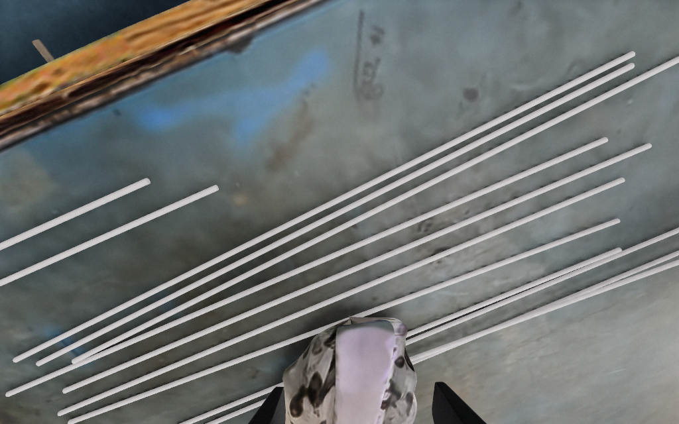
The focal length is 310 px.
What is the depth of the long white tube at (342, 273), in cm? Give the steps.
Actual span ≈ 31.0 cm
Opposite edges: (62, 391), (651, 144)
Span in pixels = √((651 − 62)² + (391 − 144)²) = 639 px
Depth = focal length × actual span / span in pixels = 310 × 31.0 / 639 = 15.0 cm
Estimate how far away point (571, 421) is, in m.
0.264
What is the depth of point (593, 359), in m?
0.227
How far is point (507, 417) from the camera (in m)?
0.244
